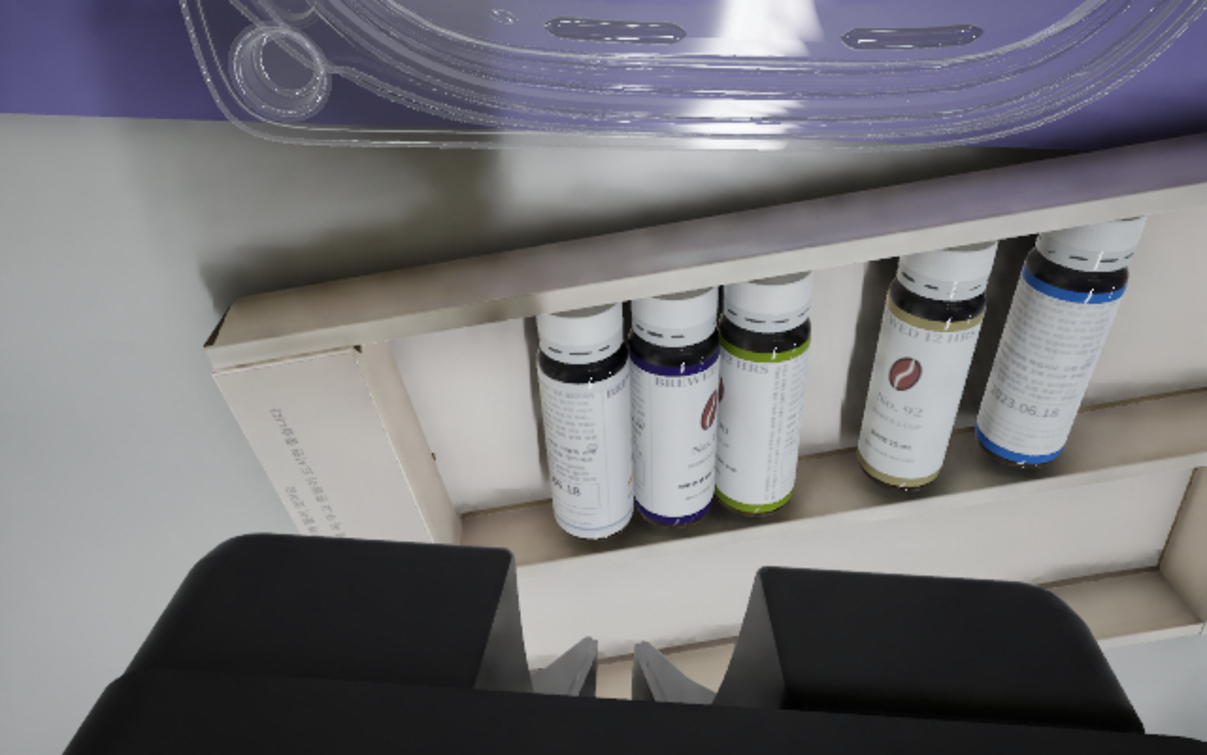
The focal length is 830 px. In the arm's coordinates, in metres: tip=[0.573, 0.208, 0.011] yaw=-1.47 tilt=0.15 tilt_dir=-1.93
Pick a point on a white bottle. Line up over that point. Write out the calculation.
White bottle: pixel (602, 395)
Going straight down, the gripper lands at: (590, 430)
Offset right in the image ≈ 0.003 m
Offset up in the image ≈ 0.011 m
Image right, in the arm's axes = (cos(yaw), sin(yaw)) = (cos(-1.47), sin(-1.47)) = (0.101, -0.995)
Image up, in the arm's axes = (-sin(yaw), cos(yaw)) = (0.995, 0.101)
Move = offset right * image right + offset up * image up = 0.003 * (0.101, -0.995) + 0.011 * (0.995, 0.101) = (0.011, -0.002) m
New position = tip + move = (0.573, 0.208) + (0.011, -0.002) = (0.584, 0.206) m
Length of the move = sqrt(0.011^2 + (-0.002)^2) = 0.011 m
Lined up already (within 0.02 m)? 0.011 < 0.02, so yes
